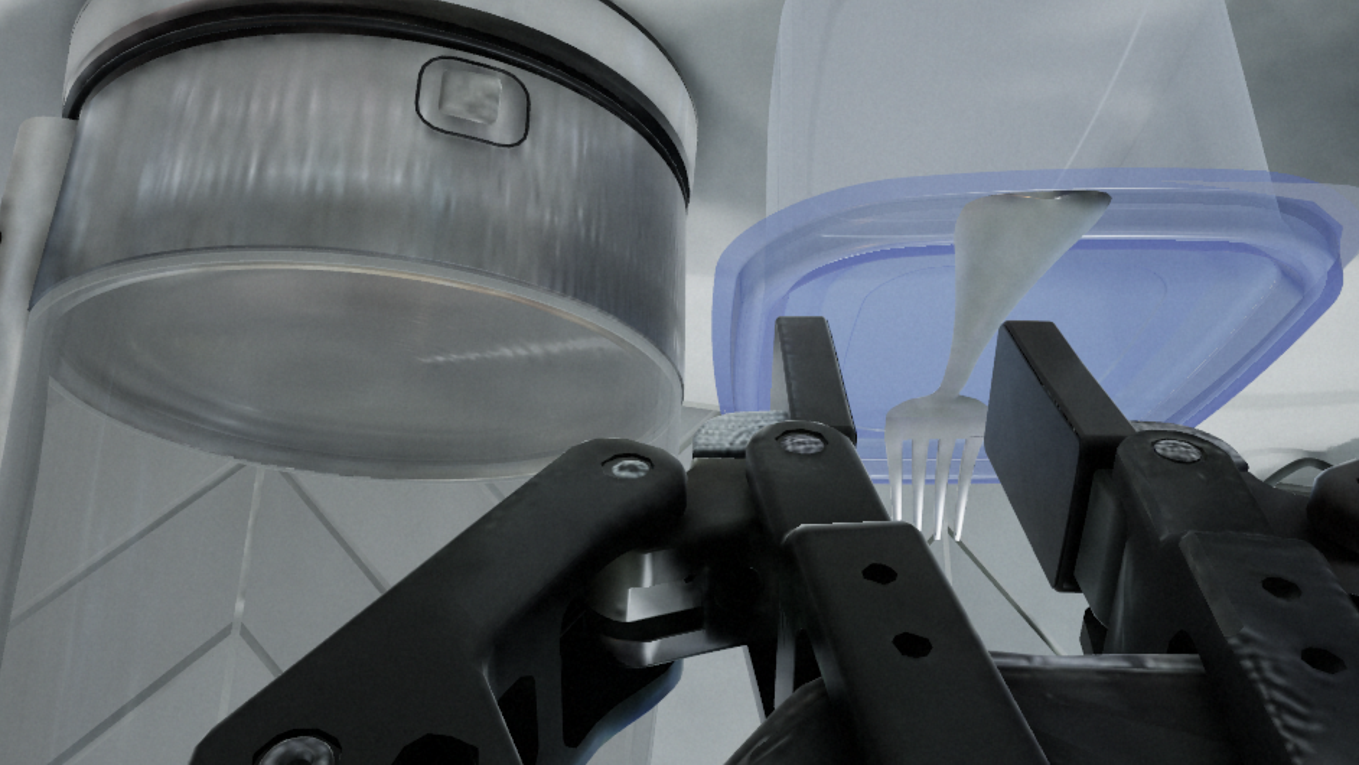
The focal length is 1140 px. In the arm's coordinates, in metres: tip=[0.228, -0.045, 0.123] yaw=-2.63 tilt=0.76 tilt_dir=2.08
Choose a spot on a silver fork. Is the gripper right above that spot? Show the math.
Silver fork: pixel (990, 285)
Where the gripper would land: above the image
Gap right in the image ~ 0.021 m
Gap up in the image ~ -0.023 m
Image right, in the arm's axes = (cos(yaw), sin(yaw)) = (cos(-2.63), sin(-2.63)) = (-0.872, -0.490)
Image up, in the arm's axes = (-sin(yaw), cos(yaw)) = (0.490, -0.872)
Move = gap right * image right + gap up * image up = 0.021 * (-0.872, -0.490) + (-0.023) * (0.490, -0.872) = (-0.030, 0.010) m
Target = tip + move = (0.228, -0.045) + (-0.030, 0.010) = (0.198, -0.035) m
Distance to move = sqrt((-0.030)**2 + 0.010**2) = 0.032 m
Lined up (within 0.02 m)? 0.032 >= 0.02, so no
